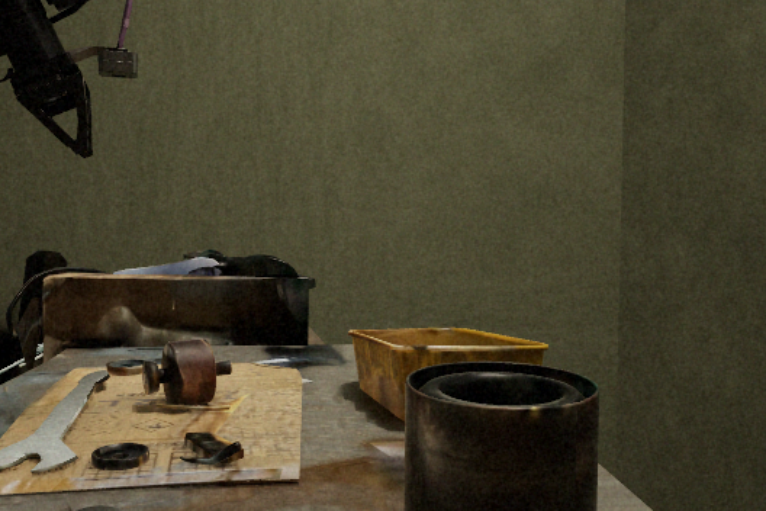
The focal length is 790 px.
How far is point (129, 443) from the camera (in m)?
0.633
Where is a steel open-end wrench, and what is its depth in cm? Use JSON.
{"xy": [52, 444], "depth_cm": 62.7}
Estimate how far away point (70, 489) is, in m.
0.554
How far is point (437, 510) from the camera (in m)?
0.459
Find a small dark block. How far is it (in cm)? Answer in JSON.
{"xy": [218, 446], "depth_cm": 63.1}
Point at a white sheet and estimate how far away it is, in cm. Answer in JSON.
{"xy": [200, 262], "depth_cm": 110.5}
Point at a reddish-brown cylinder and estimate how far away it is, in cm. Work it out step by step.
Pixel: (179, 376)
Endpoints: (142, 371), (231, 371)
Span in pixels = 231 - 142 = 89 px
True span: about 8.7 cm
Distance from the camera = focal length * true span / span in pixels = 790 * 8.7 / 89 = 77.2 cm
